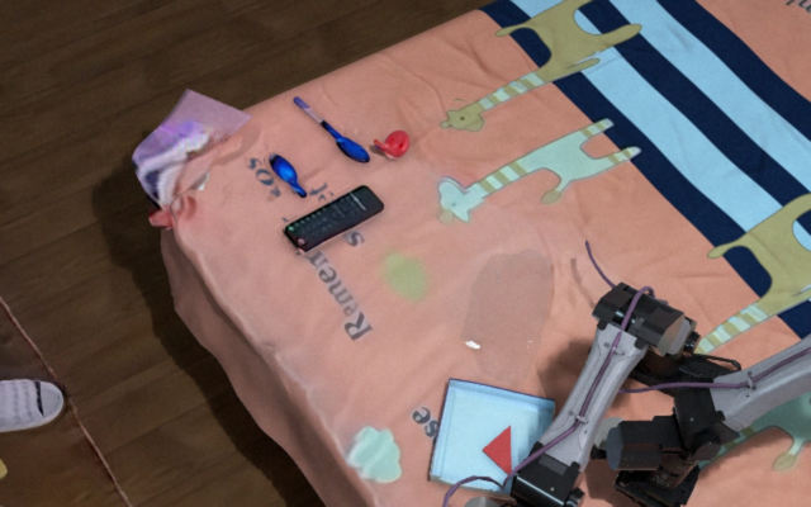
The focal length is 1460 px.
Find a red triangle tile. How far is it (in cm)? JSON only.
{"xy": [502, 454], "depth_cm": 214.5}
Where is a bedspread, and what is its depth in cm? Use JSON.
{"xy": [409, 269], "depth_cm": 235.1}
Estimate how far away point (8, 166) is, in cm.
305.9
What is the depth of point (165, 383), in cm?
274.0
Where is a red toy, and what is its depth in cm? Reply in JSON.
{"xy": [395, 150], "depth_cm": 245.8}
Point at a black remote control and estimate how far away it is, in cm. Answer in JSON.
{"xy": [327, 223], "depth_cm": 238.6}
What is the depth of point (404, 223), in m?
2.411
